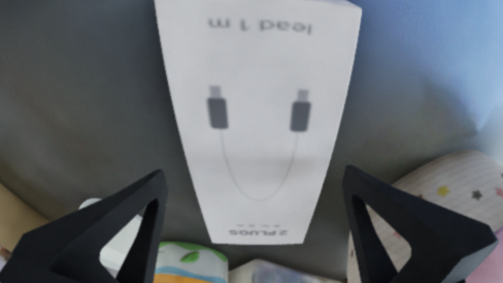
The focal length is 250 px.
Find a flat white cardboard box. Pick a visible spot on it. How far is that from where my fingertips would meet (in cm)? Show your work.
Where the fingertips would meet: at (254, 179), depth ~ 11.7 cm
Flat white cardboard box: at (239, 153), depth ~ 11.8 cm
Ahead = object depth - fingertip depth = 11.8 - 11.7 = 0.1 cm
Right of the fingertips ~ -0.7 cm
Down from the fingertips ~ -1.2 cm
Total distance = sqrt(ahead**2 + right**2 + down**2) = sqrt(0.1**2 + (-0.7)**2 + (-1.2)**2) = 1.4 cm
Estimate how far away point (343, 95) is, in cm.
9.8
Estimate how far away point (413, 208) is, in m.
0.062
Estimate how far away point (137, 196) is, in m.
0.086
